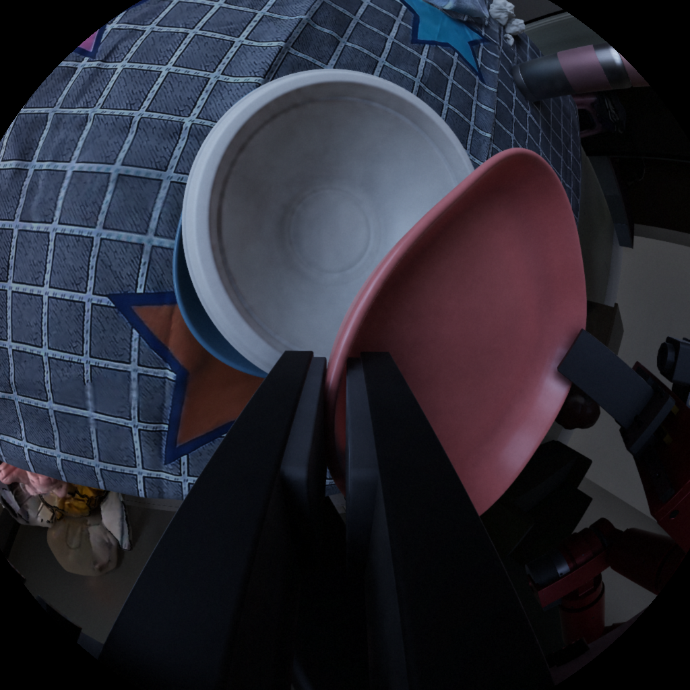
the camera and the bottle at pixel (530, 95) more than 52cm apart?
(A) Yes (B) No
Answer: (B) No
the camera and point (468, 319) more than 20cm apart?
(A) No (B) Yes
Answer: (A) No
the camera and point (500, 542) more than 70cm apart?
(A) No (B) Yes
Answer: (B) Yes
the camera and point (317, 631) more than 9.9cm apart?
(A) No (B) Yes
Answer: (B) Yes
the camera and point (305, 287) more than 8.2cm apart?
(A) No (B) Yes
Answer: (B) Yes
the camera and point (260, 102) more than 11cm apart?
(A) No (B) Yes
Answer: (A) No
